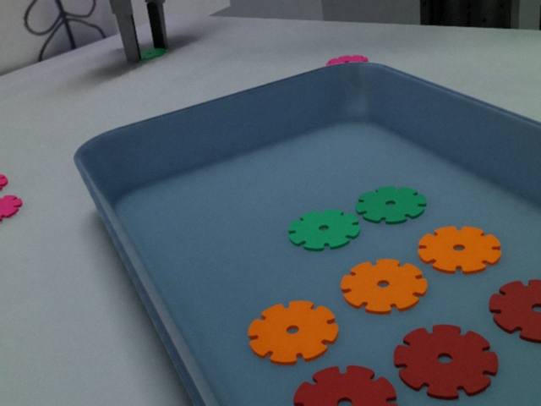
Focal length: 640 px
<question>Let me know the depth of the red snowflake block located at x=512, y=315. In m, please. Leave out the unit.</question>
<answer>0.225</answer>
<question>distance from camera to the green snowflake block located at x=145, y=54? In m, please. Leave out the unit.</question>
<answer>0.624</answer>
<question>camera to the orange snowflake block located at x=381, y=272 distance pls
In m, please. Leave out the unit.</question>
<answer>0.258</answer>
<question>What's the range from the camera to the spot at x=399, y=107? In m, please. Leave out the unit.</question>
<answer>0.368</answer>
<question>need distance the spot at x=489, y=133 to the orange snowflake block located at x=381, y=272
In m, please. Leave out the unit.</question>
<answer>0.099</answer>
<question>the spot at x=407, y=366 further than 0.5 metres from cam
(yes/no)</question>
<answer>No</answer>
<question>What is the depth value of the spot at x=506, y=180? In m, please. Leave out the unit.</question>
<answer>0.298</answer>
